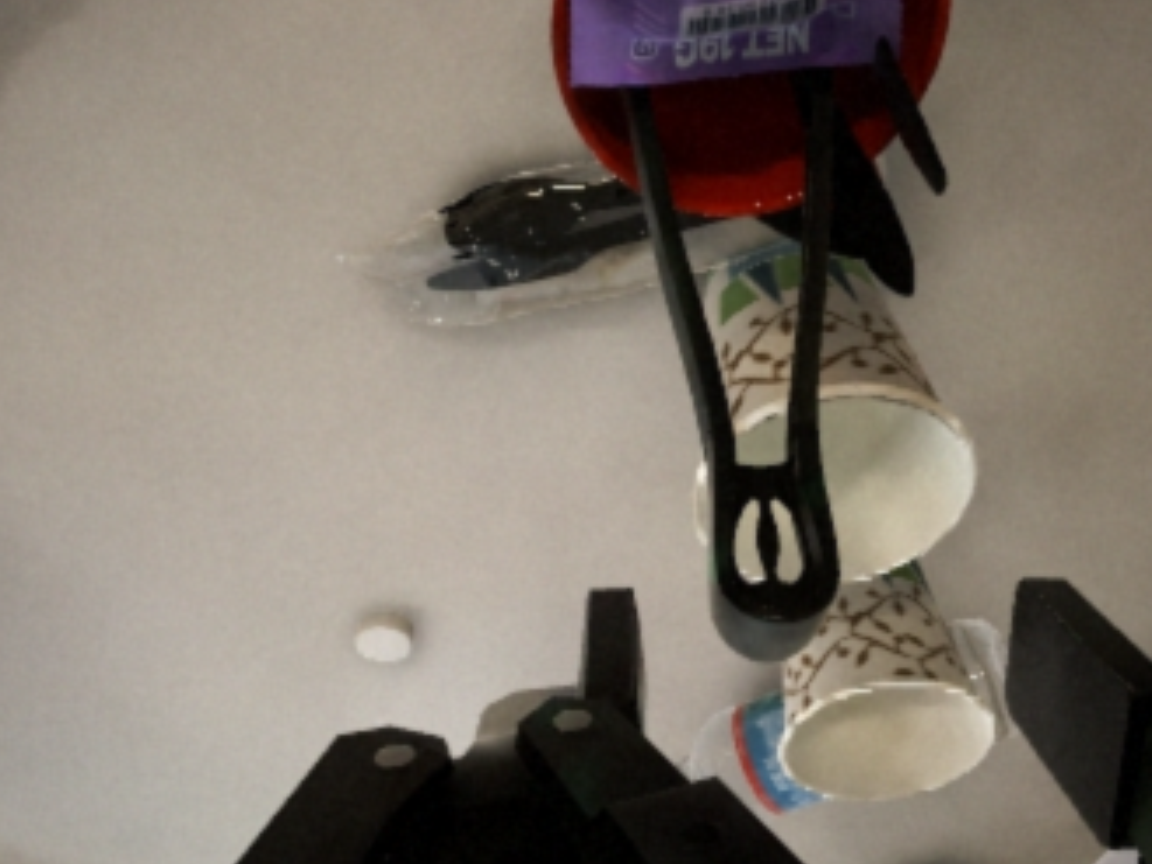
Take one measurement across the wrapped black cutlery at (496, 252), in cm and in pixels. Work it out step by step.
Physical span ≈ 4.8 cm
Edges: (482, 185), (511, 317)
Span in the image = √((511 - 482)² + (317 - 185)²) = 135 px
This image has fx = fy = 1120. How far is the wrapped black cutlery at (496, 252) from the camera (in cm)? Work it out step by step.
Depth = focal length · physical span / span in the image = 1120 · 4.8 / 135 = 39.8 cm
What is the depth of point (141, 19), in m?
0.346
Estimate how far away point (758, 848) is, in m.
0.092
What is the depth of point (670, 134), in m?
0.293
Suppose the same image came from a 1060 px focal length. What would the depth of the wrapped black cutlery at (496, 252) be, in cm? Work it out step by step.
Depth = focal length · physical span / span in the image = 1060 · 4.8 / 135 = 37.7 cm
